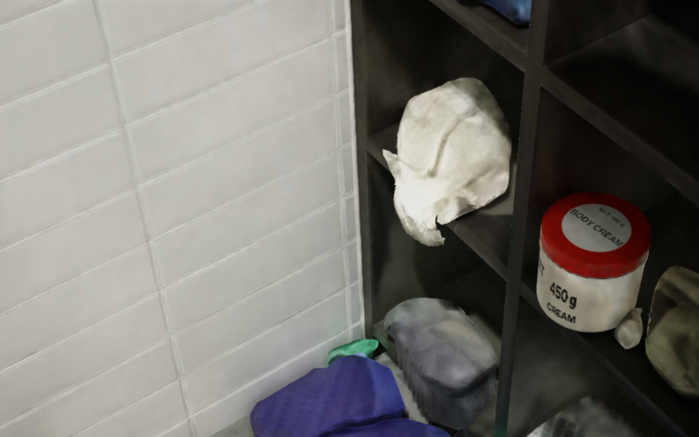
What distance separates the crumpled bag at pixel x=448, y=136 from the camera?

The depth of the crumpled bag at pixel x=448, y=136 is 1.16 m.

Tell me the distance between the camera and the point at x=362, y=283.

The camera sees the point at x=362, y=283 at a depth of 1.43 m.

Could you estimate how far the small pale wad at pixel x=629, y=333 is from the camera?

The range from the camera to the small pale wad at pixel x=629, y=333 is 1.02 m.

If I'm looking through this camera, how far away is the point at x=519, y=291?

From the lens, the point at x=519, y=291 is about 1.10 m away.

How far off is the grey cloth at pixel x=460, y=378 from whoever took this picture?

Looking through the camera, the grey cloth at pixel x=460, y=378 is about 1.28 m away.

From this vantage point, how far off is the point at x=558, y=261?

The picture puts the point at x=558, y=261 at a depth of 1.00 m.

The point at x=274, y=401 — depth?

The point at x=274, y=401 appears at a camera distance of 1.44 m.

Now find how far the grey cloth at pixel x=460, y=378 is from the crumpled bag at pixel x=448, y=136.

The 3D distance between the crumpled bag at pixel x=448, y=136 and the grey cloth at pixel x=460, y=378 comes to 0.28 m.

